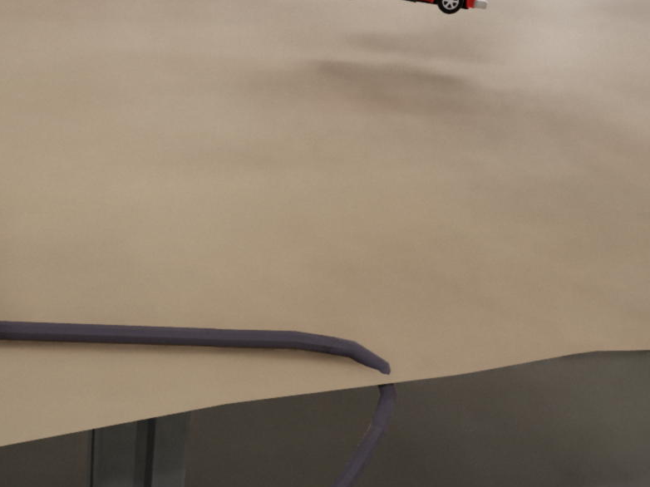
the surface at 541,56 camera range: 31.6 inches.
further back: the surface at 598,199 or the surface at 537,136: The surface at 537,136.
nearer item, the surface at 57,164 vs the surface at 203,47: The surface at 57,164.
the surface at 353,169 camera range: 18.8 inches.
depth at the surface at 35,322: 11.4 inches.
